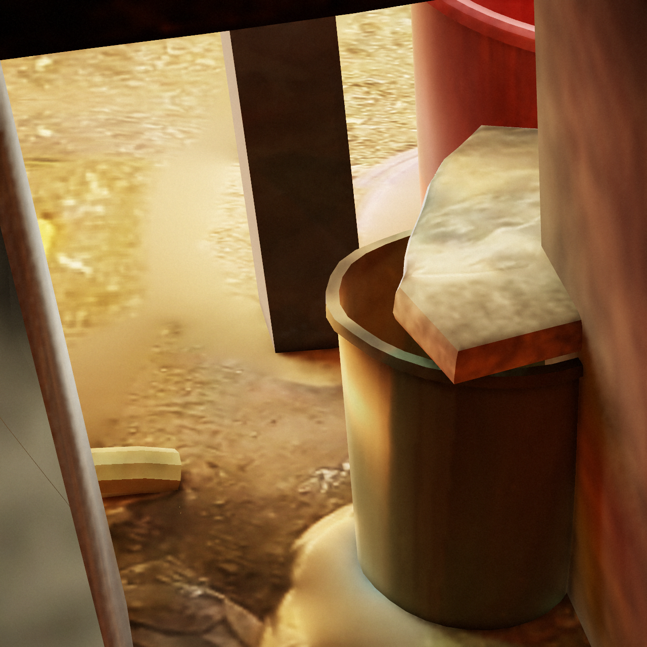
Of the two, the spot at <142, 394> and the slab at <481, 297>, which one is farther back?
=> the spot at <142, 394>
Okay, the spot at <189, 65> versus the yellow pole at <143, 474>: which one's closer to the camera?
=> the yellow pole at <143, 474>
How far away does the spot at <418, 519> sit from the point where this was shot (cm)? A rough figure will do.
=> 155 centimeters
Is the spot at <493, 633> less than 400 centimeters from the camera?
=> yes
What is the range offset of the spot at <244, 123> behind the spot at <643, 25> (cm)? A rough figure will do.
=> 70 centimeters
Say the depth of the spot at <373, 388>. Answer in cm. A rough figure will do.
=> 151 centimeters
